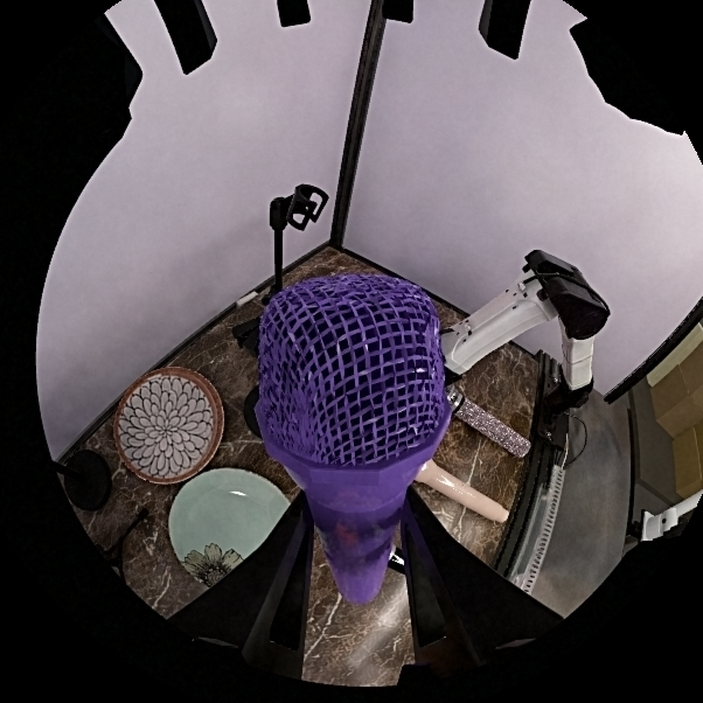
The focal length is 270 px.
In 3D, how far are the fingertips from the white petal patterned plate @ column 189, row 418?
[1] 41.8 centimeters
[2] 26.7 centimeters
[1]
Please say distance from gripper finger tip until the pale pink microphone @ column 444, row 481.
[1] 35.7 centimeters
[2] 17.0 centimeters
[3] 3.8 centimeters
[4] 8.1 centimeters
[1]
